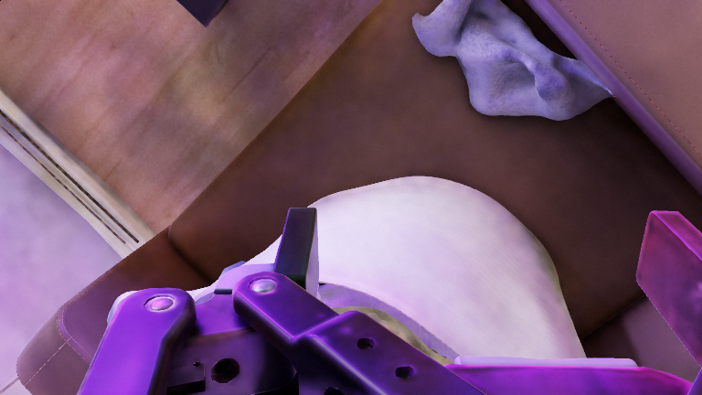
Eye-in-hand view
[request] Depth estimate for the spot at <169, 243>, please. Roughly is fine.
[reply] 86 centimeters
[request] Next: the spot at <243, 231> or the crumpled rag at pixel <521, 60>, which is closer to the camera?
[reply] The crumpled rag at pixel <521, 60>
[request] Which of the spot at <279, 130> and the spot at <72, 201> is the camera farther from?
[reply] The spot at <72, 201>
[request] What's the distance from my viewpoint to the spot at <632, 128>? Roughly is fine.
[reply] 71 centimeters
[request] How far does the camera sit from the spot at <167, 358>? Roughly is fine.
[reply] 10 centimeters
